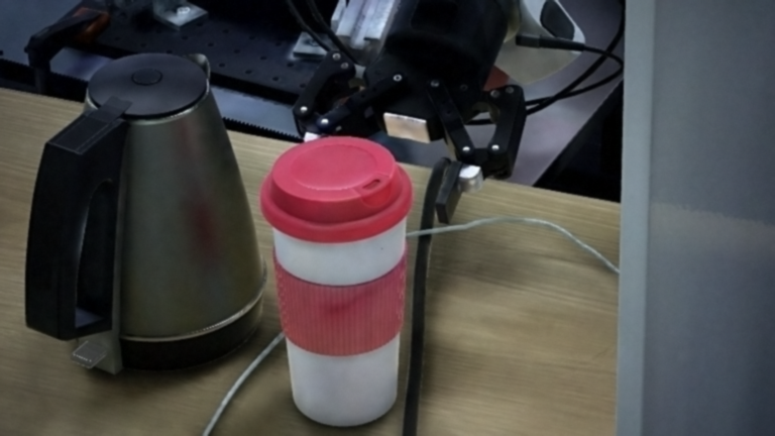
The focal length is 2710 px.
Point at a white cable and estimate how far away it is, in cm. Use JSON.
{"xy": [450, 227], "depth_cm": 190.5}
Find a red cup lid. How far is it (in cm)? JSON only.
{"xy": [323, 180], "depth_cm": 168.6}
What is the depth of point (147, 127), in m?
1.73
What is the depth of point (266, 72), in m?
2.24
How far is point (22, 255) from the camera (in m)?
1.93
